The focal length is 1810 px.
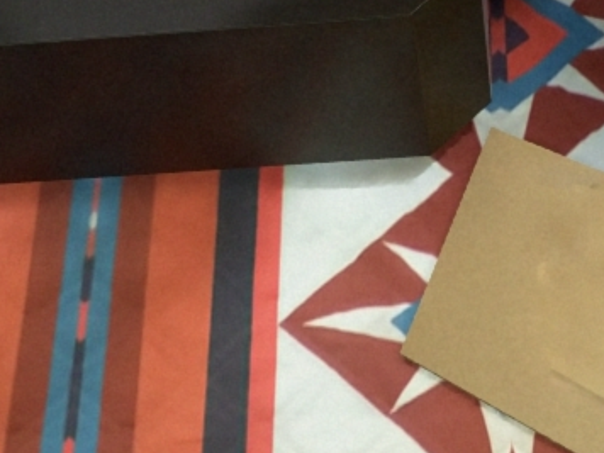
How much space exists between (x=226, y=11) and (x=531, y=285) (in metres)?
0.389

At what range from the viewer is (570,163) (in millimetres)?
1790

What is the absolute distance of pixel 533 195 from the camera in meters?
1.775

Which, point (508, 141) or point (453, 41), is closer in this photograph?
point (453, 41)

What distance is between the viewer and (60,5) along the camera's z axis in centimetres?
166.7

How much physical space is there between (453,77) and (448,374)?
28.2cm

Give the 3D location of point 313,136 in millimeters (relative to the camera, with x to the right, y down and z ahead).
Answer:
(11, -87, 1750)

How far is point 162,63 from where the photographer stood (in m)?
1.666

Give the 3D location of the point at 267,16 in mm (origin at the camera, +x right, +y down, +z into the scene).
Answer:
(-31, -187, 1625)

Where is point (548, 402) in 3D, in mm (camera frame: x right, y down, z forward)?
(226, 162, 1644)

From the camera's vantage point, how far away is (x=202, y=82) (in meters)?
1.687

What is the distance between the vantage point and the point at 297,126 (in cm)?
173.8

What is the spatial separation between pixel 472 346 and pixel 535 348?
5.9cm

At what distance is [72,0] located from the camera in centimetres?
166.8

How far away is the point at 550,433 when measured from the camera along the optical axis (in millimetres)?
1626

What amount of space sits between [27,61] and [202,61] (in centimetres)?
15.9

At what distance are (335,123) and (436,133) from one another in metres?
0.102

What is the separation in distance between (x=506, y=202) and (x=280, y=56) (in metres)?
0.283

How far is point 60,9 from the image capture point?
1.665 m
